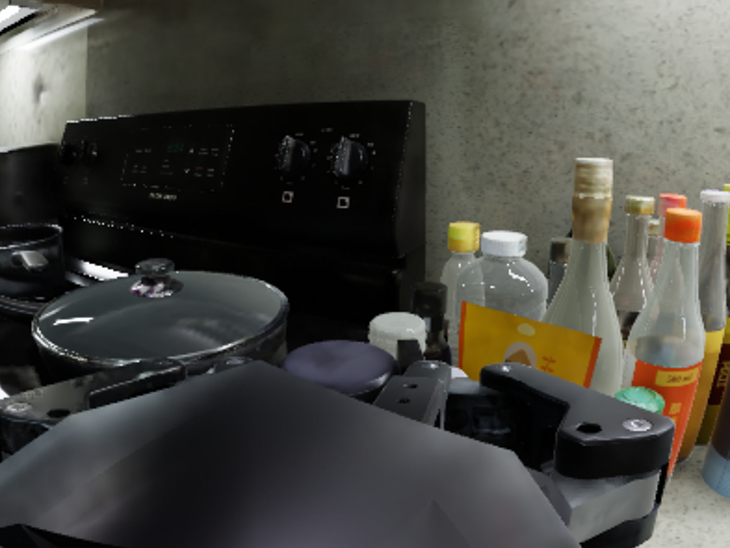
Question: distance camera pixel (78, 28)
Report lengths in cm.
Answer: About 90 cm.

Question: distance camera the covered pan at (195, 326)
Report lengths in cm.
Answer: About 41 cm.

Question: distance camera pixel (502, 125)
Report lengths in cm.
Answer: About 57 cm.

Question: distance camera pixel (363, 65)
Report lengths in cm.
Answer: About 63 cm.

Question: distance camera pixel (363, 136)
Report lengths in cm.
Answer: About 56 cm.

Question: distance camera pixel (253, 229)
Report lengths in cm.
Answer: About 64 cm.

